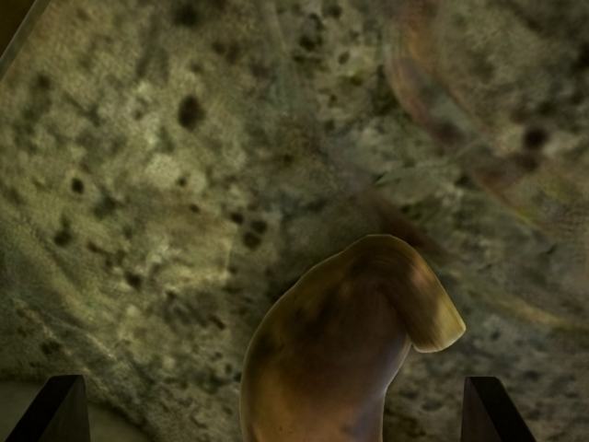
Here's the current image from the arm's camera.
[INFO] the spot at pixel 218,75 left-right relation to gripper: Left.
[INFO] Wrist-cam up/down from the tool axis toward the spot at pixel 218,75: Up.
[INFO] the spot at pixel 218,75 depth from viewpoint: 17.0cm.
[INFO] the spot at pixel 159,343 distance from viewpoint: 22.1cm.
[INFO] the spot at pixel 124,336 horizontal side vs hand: Left.
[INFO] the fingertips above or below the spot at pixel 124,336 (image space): Below.
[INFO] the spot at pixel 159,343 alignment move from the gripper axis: 4.2cm left, 2.8cm down.
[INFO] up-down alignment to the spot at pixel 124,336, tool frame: 2.7cm down.
